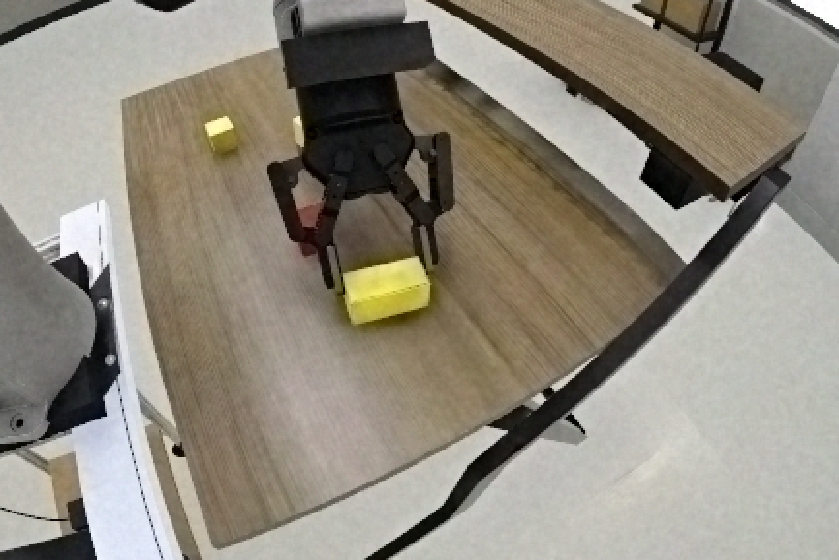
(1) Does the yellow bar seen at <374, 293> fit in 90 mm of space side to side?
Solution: yes
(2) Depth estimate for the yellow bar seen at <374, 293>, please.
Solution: 343 mm
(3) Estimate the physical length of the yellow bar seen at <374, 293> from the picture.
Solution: 64 mm
